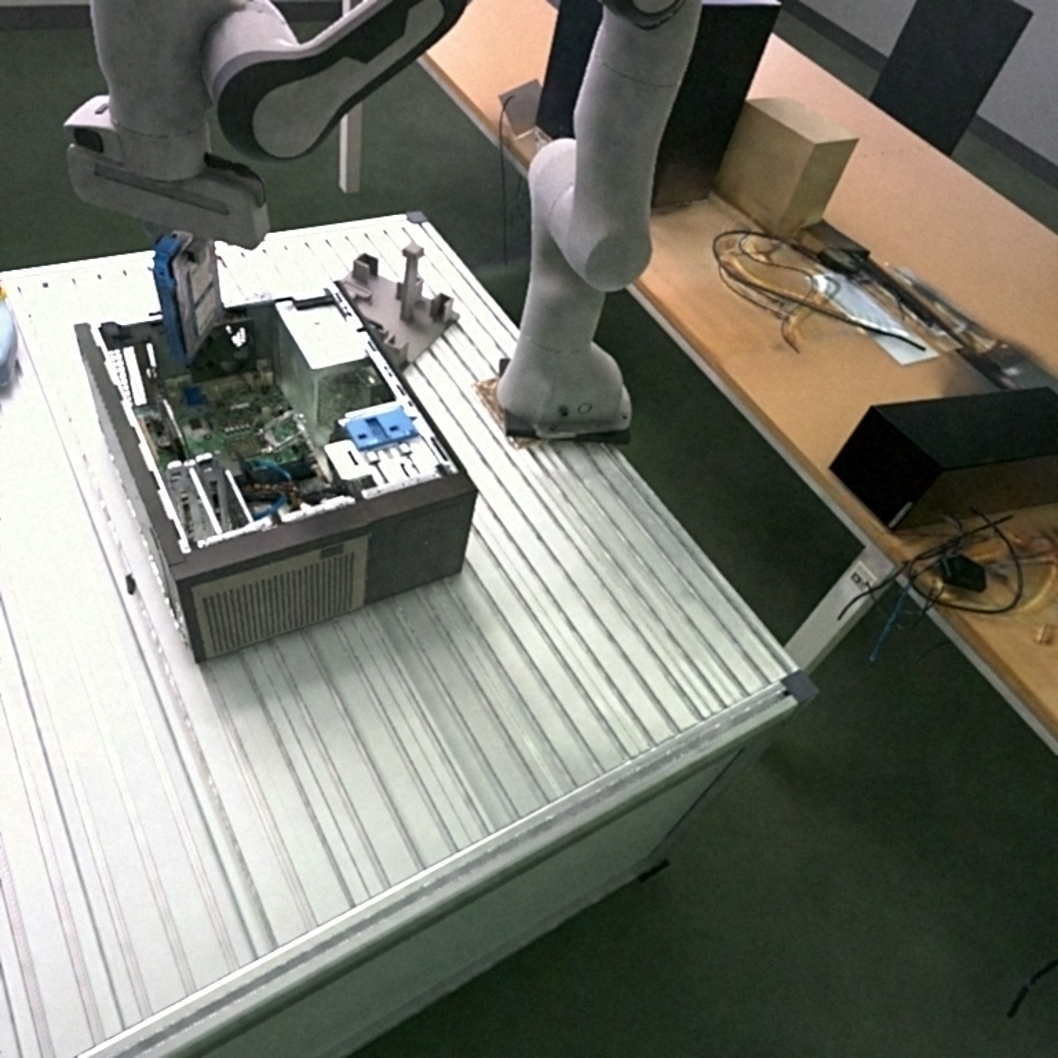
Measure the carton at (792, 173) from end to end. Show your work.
True size ~ 26.7 cm
Endpoints: (730, 143), (833, 193)
Size in the image = sqrt((833 - 730)**2 + (193 - 143)**2) = 114 px
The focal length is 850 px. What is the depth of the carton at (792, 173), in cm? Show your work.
Distance = focal length * true size / size in the image = 850 * 26.7 / 114 = 199.1 cm
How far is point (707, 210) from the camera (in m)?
2.044
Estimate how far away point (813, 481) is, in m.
1.563
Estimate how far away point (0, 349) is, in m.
1.197
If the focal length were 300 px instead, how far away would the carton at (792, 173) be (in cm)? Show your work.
Distance = focal length * true size / size in the image = 300 * 26.7 / 114 = 70.3 cm
